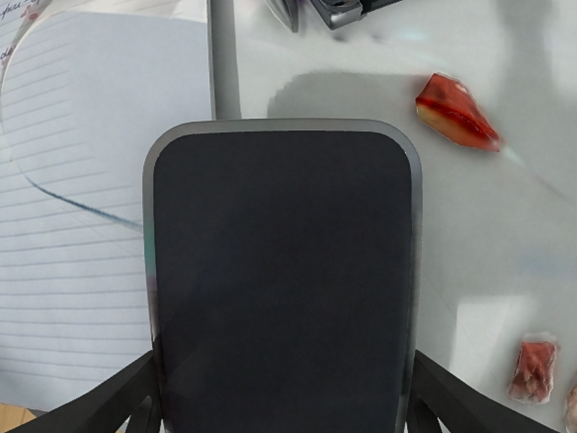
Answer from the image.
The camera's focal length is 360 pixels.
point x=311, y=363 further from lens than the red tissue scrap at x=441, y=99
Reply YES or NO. NO
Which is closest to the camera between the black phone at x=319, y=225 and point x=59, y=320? the black phone at x=319, y=225
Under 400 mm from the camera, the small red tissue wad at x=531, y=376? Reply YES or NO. YES
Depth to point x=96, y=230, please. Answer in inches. 5.4 in
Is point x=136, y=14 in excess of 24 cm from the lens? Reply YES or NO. NO
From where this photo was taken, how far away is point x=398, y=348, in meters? 0.095 m
